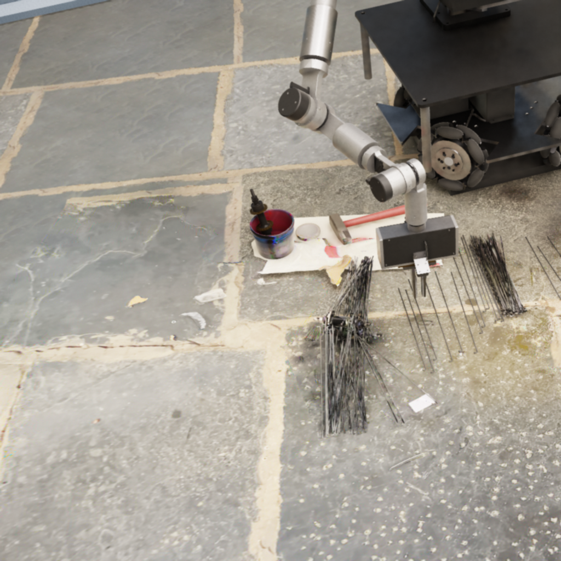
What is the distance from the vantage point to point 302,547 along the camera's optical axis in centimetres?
174.9

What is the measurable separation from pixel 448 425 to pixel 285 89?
137.3 centimetres

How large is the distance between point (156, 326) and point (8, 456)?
43.3 centimetres

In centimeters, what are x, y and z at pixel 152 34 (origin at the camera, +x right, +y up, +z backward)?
(-42.4, 81.4, -334.2)

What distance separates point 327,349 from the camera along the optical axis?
80.45 inches

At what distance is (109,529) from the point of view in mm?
1831

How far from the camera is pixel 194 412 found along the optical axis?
6.638 feet

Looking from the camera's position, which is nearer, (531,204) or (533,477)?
(533,477)

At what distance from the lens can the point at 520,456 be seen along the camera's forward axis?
1.84 metres

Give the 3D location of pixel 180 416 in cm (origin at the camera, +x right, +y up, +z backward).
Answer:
(-20.0, -27.2, -202.1)

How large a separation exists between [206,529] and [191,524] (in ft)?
0.10

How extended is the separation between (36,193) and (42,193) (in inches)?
0.69

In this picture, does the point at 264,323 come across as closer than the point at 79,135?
Yes

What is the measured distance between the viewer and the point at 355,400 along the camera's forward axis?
6.447ft

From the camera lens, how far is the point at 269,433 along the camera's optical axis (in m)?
1.96

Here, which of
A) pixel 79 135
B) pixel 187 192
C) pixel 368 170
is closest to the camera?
pixel 368 170

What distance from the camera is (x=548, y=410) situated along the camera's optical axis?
6.267 ft
